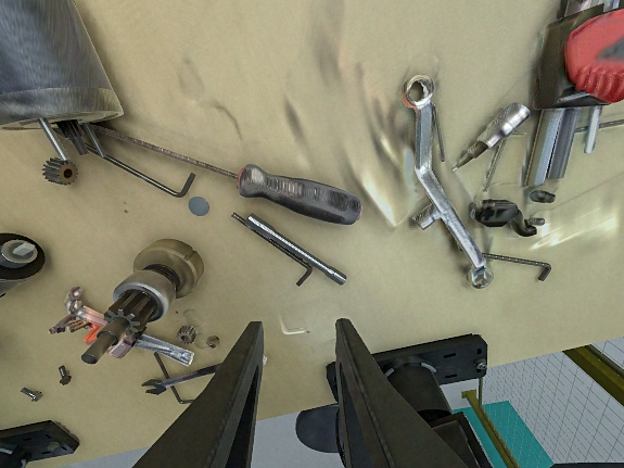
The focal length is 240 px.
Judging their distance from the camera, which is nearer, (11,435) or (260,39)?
(260,39)

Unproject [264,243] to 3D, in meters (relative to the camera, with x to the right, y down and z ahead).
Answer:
(-0.049, 0.010, 0.245)

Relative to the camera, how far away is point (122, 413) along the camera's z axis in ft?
1.179

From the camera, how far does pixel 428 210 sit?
8.74 inches

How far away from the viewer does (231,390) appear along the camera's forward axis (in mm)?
62

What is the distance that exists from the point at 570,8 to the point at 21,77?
0.343 metres

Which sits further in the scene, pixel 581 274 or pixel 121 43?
pixel 581 274

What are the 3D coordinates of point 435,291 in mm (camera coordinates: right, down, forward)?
(140, 65, 277)

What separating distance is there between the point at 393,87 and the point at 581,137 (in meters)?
0.171

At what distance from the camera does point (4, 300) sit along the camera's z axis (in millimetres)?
265

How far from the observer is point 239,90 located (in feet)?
0.612

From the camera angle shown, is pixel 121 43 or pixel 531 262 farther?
pixel 531 262

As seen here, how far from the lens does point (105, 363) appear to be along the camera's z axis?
0.313m

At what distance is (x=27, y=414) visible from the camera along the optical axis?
355 mm

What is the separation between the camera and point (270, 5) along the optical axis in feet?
0.542

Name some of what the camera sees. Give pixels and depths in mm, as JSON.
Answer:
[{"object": "silver combination wrench", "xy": [169, 382], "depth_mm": 318}, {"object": "silver ring wrench", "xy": [475, 258], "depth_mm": 234}]

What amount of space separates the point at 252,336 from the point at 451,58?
0.232 metres

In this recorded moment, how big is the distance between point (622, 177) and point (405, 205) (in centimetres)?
19.7
